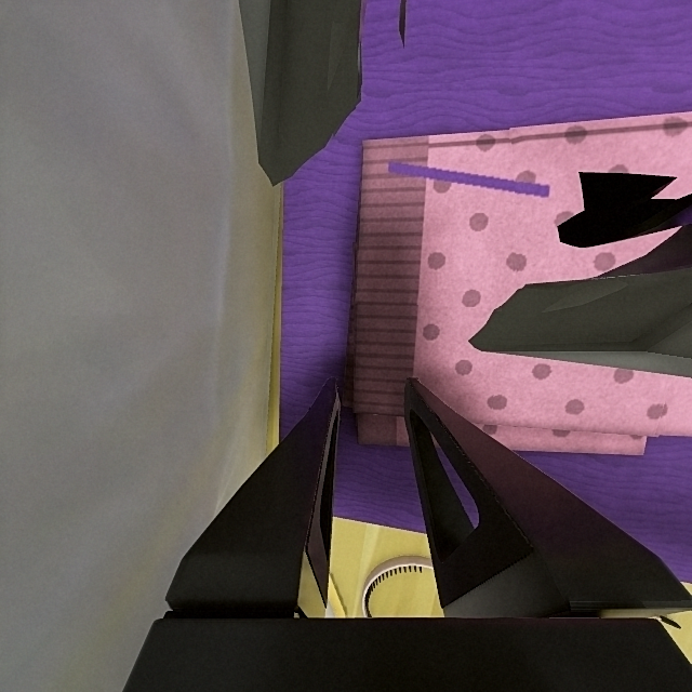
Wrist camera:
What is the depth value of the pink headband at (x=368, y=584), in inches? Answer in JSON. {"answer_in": 10.6}
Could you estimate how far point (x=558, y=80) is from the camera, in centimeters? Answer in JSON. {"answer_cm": 10.6}
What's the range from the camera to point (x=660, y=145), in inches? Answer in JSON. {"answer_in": 3.7}
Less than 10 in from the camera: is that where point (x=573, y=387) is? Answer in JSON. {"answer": true}
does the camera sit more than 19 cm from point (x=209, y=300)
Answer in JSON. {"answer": false}
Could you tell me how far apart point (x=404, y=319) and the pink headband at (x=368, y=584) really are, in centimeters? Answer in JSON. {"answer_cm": 33.2}
